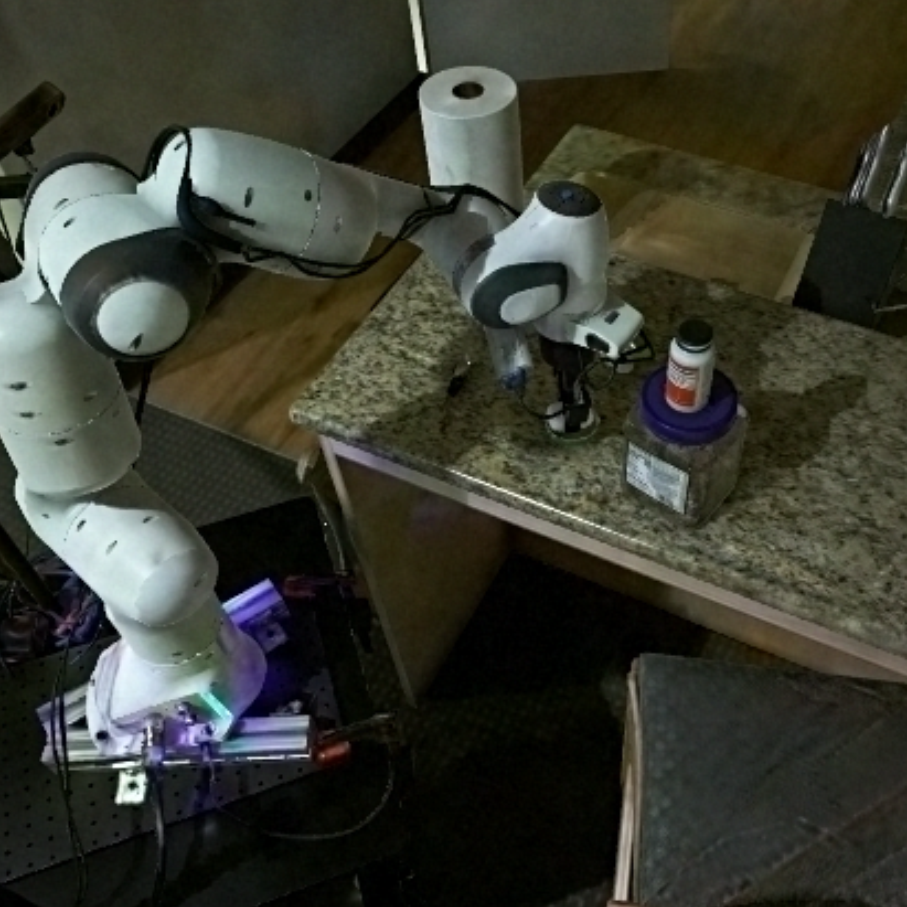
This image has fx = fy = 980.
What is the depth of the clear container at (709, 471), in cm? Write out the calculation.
True span ~ 14.5 cm
Opposite edges: (622, 462), (739, 467)
Apparent span = sqrt((739 - 622)**2 + (467 - 462)**2) = 117 px
Depth = focal length * true span / apparent span = 980 * 14.5 / 117 = 121.5 cm
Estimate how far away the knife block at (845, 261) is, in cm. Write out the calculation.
True span ~ 13.5 cm
Opposite edges: (810, 250), (895, 278)
Apparent span = sqrt((895 - 810)**2 + (278 - 250)**2) = 89 px
Depth = focal length * true span / apparent span = 980 * 13.5 / 89 = 148.7 cm
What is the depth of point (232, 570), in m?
1.463
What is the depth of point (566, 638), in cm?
222.3
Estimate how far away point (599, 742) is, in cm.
207.3
